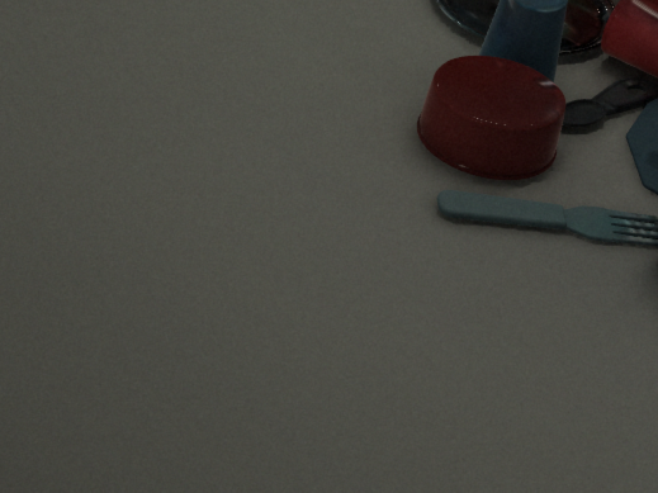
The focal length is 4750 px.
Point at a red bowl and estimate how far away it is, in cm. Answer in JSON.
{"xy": [506, 142], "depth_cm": 226.2}
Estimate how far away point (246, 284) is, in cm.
214.3
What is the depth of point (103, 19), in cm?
230.8
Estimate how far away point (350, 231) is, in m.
2.20
